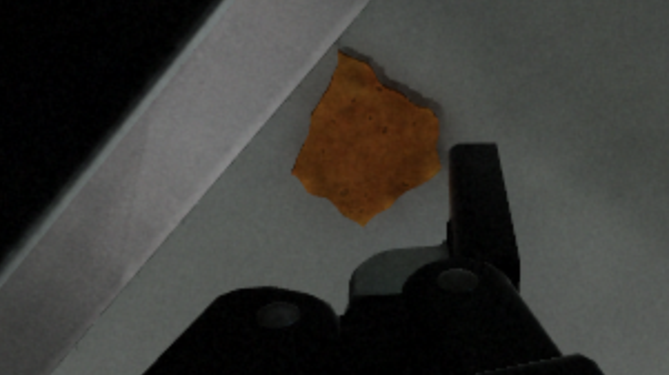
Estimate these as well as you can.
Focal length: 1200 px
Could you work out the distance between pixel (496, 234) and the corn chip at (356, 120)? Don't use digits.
Fifty-seven millimetres.
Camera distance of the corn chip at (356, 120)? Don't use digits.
One hundred ninety-two millimetres.
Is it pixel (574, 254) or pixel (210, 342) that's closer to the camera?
Pixel (210, 342).
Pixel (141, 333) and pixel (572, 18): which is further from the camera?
Pixel (141, 333).
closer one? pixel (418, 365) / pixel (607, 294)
Pixel (418, 365).
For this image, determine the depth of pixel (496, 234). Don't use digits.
One hundred thirty-nine millimetres.
